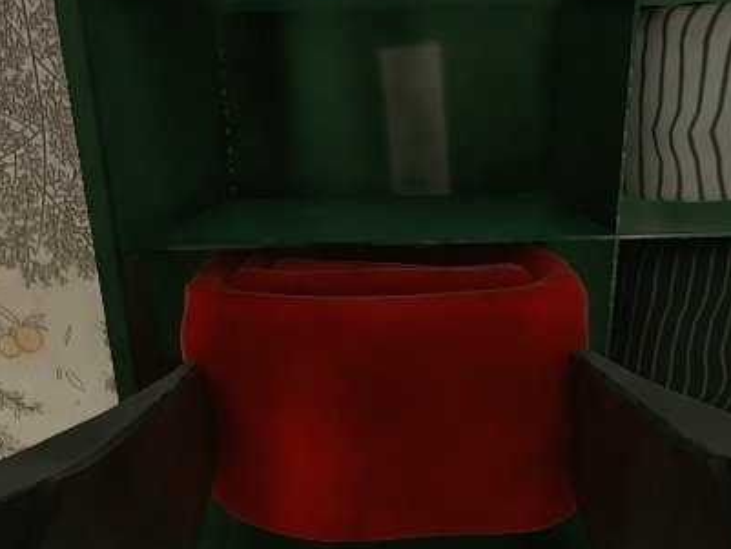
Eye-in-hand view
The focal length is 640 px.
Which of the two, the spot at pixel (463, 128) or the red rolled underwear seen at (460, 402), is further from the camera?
the spot at pixel (463, 128)
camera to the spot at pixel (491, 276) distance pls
13.7 cm
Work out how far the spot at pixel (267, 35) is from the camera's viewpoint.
20.6 cm
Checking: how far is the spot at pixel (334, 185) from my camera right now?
21.9 cm
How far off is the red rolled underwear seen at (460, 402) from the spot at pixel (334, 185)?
11.0 cm
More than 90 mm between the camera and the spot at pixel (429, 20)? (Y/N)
Y
